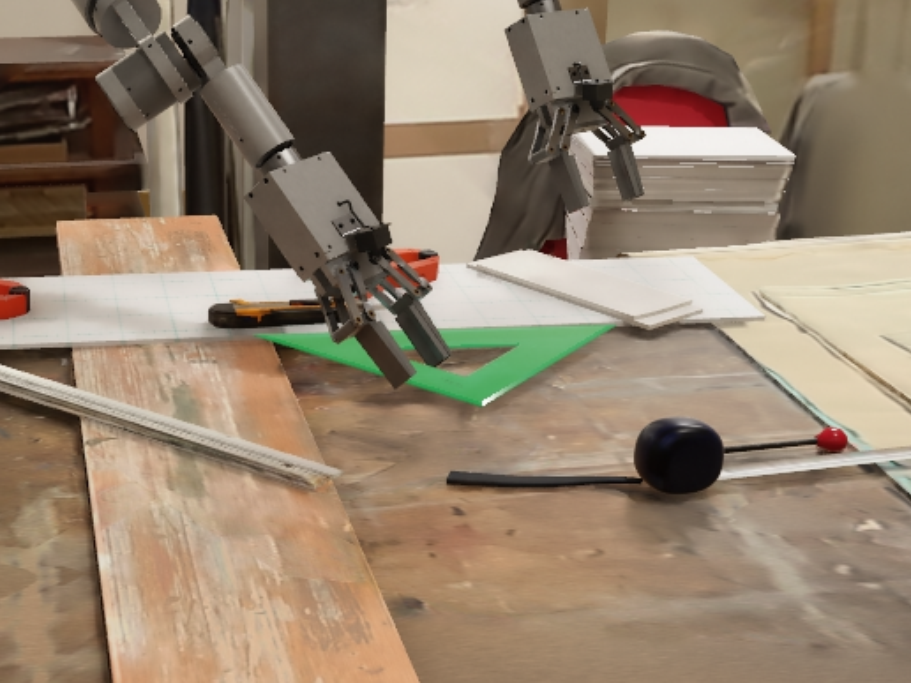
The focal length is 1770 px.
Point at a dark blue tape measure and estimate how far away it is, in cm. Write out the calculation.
Location: (678, 465)
Opposite edges: (681, 416), (681, 494)
Size in pixels = 494 - 416 = 78 px
Actual size ≈ 5.9 cm
Depth = focal length * actual size / size in pixels = 1770 * 5.9 / 78 = 133.9 cm
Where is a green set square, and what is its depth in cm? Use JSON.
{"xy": [544, 348], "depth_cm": 161.6}
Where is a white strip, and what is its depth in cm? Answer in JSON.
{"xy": [595, 286], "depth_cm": 178.1}
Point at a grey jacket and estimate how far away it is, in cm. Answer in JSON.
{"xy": [673, 60], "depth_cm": 274.9}
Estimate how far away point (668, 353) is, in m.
1.659
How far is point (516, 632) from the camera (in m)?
1.161
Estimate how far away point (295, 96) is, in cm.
205.7
